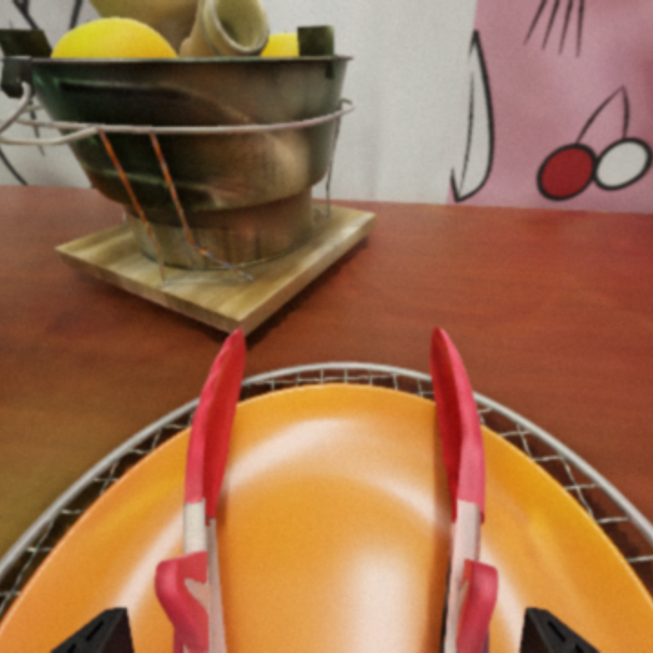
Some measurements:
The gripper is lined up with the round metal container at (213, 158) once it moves 7.1 centimeters to the left and 14.1 centimeters up.
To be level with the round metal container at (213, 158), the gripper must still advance 15.2 centimeters.
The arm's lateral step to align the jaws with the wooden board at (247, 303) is 5.8 centimeters to the left.
